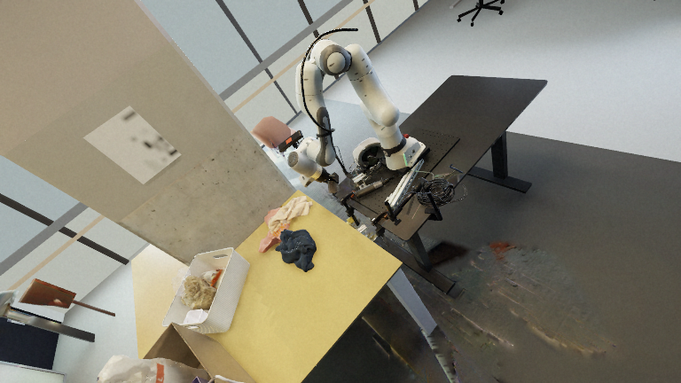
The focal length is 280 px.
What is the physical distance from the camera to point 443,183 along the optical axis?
1.320 meters

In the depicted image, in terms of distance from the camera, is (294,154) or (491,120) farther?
(491,120)

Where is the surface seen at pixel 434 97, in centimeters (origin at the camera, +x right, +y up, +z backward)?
(62.2, 62.8, -184.2)

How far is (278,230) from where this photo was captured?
5.265ft

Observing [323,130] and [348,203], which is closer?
[323,130]

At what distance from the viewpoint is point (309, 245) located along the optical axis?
54.46 inches

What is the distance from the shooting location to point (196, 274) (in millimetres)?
1531

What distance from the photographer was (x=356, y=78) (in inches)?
43.53

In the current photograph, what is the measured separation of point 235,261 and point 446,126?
1387mm

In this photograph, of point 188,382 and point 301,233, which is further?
point 301,233

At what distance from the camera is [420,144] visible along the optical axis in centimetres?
147.6

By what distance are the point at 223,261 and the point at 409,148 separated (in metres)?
1.190

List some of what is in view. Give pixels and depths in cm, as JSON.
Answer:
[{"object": "cream cloth", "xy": [299, 203], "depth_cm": 165.8}]

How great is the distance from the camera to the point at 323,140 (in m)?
1.153

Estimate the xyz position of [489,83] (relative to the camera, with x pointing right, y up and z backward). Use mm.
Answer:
(907, 654, -1682)

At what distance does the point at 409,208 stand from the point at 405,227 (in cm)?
10.5

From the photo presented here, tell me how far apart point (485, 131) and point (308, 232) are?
42.13 inches

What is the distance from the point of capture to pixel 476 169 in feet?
7.215
